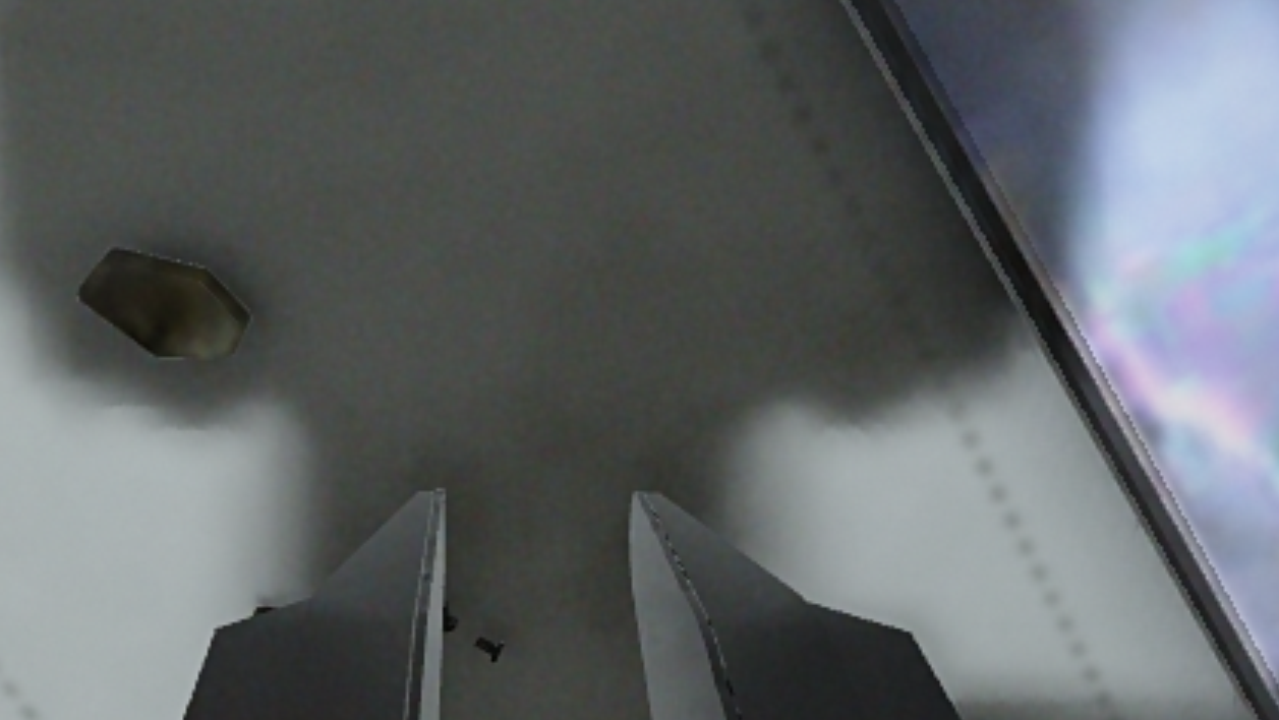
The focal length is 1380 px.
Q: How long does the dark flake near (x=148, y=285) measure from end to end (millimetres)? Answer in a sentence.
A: In the real world, the longest dimension of the dark flake near (x=148, y=285) is about 15 millimetres.
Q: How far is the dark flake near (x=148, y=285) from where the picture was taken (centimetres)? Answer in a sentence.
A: The dark flake near (x=148, y=285) is at a depth of 12.5 centimetres.
